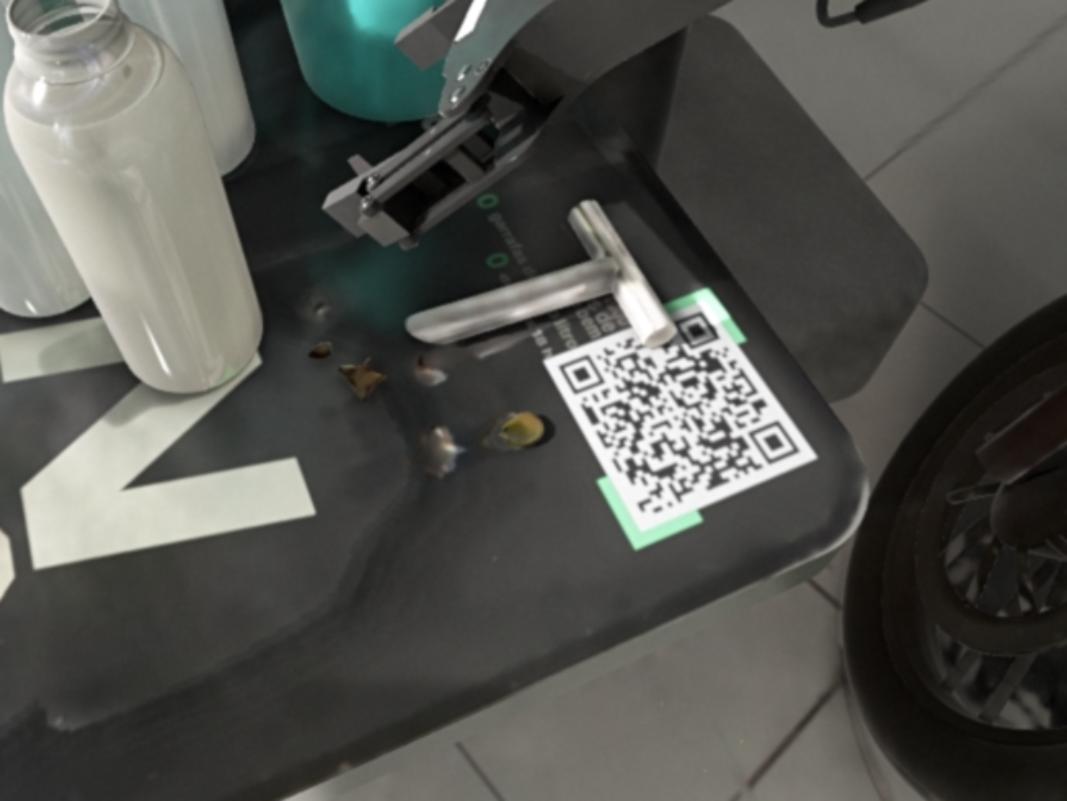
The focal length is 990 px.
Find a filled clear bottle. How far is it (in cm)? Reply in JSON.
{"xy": [98, 163], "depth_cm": 34.5}
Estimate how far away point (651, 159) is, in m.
0.959
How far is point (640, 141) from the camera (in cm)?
92.2
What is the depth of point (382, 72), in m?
0.541
